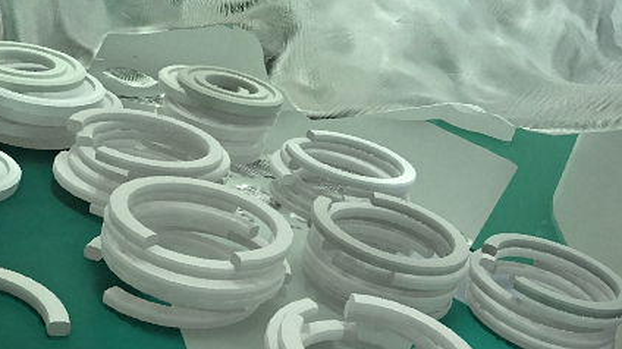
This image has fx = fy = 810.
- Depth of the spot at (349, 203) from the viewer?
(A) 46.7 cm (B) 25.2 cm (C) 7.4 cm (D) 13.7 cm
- B
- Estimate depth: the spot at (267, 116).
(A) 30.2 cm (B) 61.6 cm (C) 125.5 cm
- A
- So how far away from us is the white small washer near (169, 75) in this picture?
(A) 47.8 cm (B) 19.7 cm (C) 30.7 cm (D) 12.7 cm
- C
